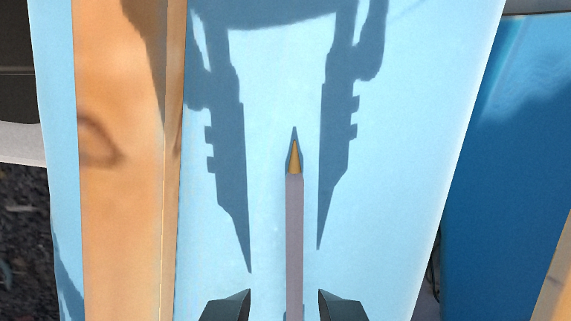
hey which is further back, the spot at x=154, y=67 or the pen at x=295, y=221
The pen at x=295, y=221
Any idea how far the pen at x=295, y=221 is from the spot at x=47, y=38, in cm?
Roughly 13.2 cm
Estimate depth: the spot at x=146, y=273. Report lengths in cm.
Roughly 16.2 cm
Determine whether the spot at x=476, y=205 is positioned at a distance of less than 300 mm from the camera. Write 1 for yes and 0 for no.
0
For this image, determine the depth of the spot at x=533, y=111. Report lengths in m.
Roughly 0.669 m
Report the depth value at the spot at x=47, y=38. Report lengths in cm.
Roughly 18.8 cm
